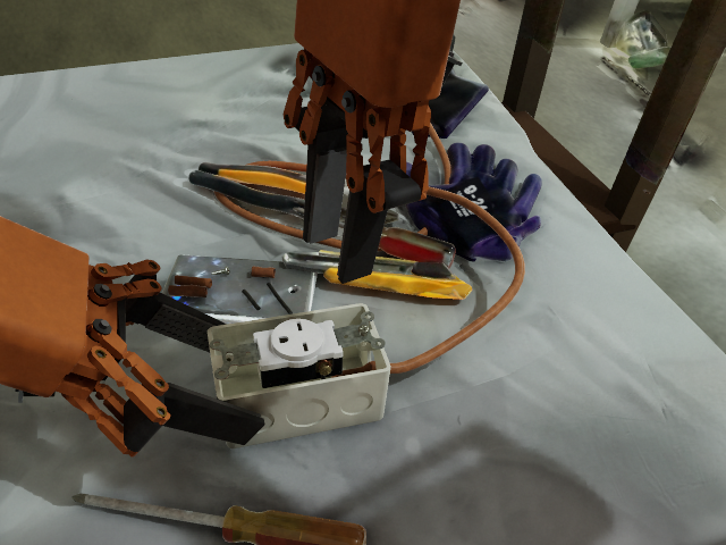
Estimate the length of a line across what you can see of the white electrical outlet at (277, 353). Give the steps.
Actual span ~ 9.1 cm
Endpoints: (223, 363), (373, 336)
Span in pixels = sqrt((373 - 223)**2 + (363 - 336)**2) = 152 px
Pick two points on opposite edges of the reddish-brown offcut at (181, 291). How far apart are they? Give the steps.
Actual span ~ 2.9 cm
Endpoints: (167, 291), (207, 291)
Span in pixels = 207 - 167 = 40 px
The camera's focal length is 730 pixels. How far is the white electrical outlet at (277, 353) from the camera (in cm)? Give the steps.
Distance = focal length * actual span / span in pixels = 730 * 9.1 / 152 = 43.7 cm
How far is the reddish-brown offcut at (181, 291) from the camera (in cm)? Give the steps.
Distance = focal length * actual span / span in pixels = 730 * 2.9 / 40 = 52.9 cm
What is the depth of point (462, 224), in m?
0.610
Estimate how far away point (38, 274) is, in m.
0.366
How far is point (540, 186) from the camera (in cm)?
67.1
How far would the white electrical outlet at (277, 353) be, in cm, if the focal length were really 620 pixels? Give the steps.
Distance = focal length * actual span / span in pixels = 620 * 9.1 / 152 = 37.1 cm
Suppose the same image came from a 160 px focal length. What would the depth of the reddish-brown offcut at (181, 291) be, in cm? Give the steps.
Distance = focal length * actual span / span in pixels = 160 * 2.9 / 40 = 11.6 cm
